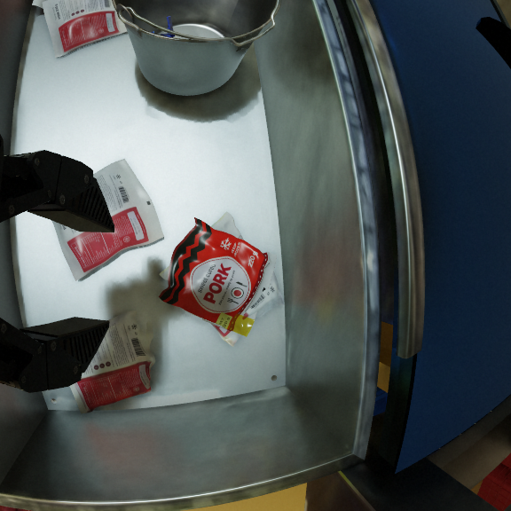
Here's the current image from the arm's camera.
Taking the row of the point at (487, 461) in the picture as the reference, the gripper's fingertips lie above it.
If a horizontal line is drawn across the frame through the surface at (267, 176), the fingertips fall below it.
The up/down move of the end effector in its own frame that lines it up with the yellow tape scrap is 7 cm down.
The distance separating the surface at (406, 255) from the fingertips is 26 cm.
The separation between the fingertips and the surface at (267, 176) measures 38 cm.
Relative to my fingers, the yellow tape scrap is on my right.
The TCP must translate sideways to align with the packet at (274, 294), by 17 cm right.
